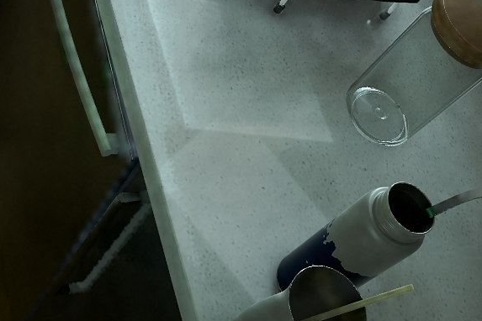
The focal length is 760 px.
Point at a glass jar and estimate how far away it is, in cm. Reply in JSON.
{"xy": [436, 75], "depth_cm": 90.8}
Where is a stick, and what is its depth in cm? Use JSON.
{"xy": [400, 290], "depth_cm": 66.0}
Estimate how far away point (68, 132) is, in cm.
113.6
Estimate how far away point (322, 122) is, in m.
1.006
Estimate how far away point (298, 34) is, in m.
1.068
